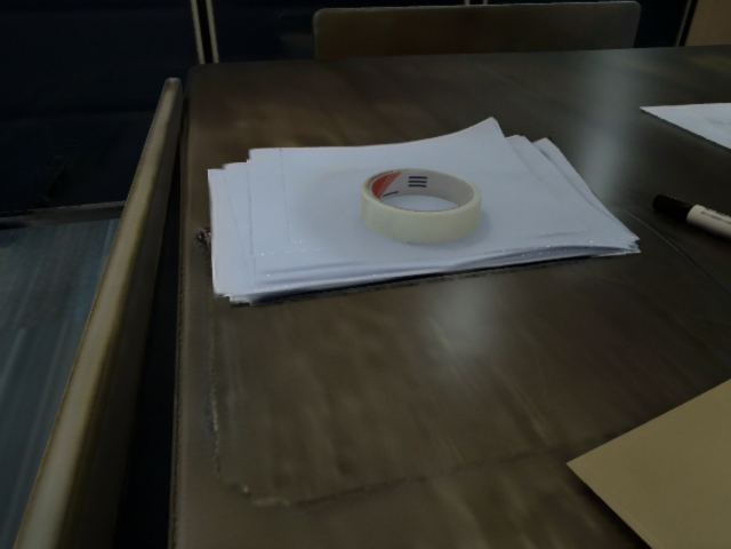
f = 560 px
### The marker at (675, 207) is how far from the white paper sheet at (705, 121)?
About 33.1 cm

### Depth order question: does the masking tape roll at (449, 183) come after the spot at (657, 114) going away from the camera?
No

### The white paper sheet at (705, 121) is less than 100 cm from camera, true?
Yes

### which is deeper the spot at (540, 154) or the marker at (675, 207)
The spot at (540, 154)

### Quick sanity check: the spot at (568, 291) more than 90 cm out from the camera?
No

### Straight-line distance, the spot at (150, 469) to the masking tape roll at (449, 183)?
About 30.7 cm

### checking depth order, the spot at (79, 267) or the spot at (150, 469) nearer the camera?
The spot at (150, 469)

